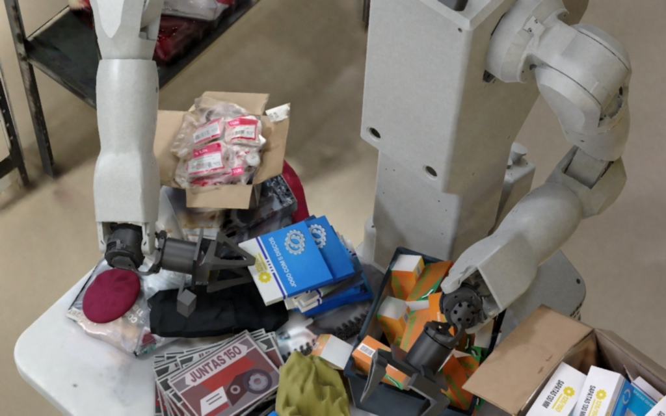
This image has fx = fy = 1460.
distance camera the spot at pixel [185, 397]
In m, please. No need to be exact.
2.5m.
Estimate the depth separation of the spot at pixel [64, 279] relative to the spot at pixel [509, 90]. In m, please. No need to be exact.
1.2m.
Less than 6m from the camera: is that where the flat packet located at [255, 376] is? (yes/no)
Yes.
Camera-to-flat parts box located at [291, 270] range? In m, please. No need to be exact.
2.5m.
ok so the spot at pixel [622, 50] and the spot at pixel [4, 234], which one is further away from the camera in this shot
The spot at pixel [4, 234].
How far is the spot at pixel [238, 303] from me, looking through this camera? In m, please. No need to be exact.
2.6m.
